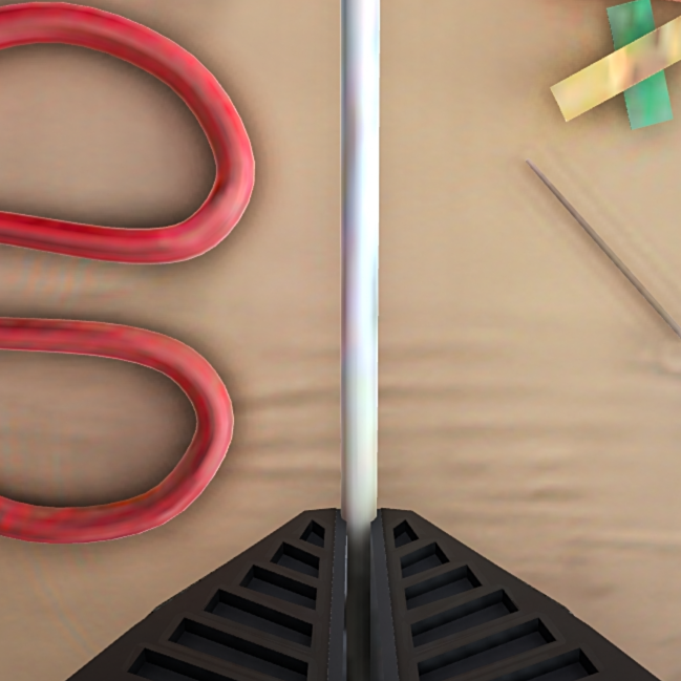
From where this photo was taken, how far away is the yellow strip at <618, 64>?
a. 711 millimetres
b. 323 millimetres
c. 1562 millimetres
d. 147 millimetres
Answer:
d
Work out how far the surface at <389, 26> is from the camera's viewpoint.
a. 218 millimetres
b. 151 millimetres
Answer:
b
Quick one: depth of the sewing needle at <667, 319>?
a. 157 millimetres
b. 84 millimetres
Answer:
a
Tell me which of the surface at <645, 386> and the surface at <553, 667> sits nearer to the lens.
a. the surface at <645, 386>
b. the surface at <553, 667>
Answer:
b
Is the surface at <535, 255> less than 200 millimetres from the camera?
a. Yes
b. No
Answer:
a
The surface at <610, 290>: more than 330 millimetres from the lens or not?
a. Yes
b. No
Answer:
b
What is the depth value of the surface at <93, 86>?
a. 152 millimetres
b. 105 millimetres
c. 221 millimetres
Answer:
a
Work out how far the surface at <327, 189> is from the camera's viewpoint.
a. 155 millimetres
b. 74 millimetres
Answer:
a
